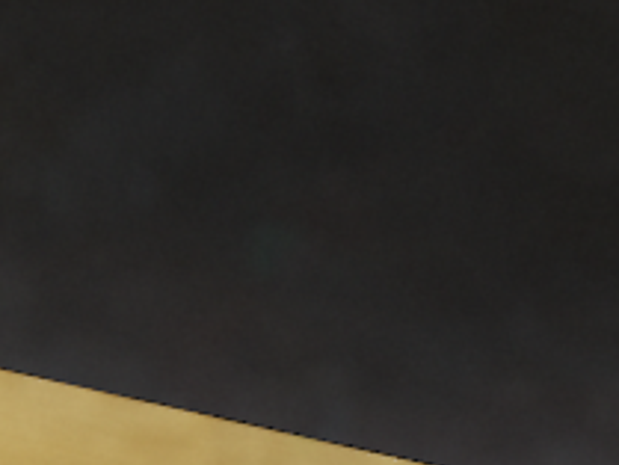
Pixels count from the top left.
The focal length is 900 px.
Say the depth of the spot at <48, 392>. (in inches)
Depth: 6.5 inches.
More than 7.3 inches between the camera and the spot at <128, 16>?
nope
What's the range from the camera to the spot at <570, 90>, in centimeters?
Close to 10.2 centimeters.
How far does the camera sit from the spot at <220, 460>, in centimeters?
Looks like 16.2 centimeters.
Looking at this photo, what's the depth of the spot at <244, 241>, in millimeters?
Looks like 126 millimeters.
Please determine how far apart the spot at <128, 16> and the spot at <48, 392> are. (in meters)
That's roughly 0.091 meters.
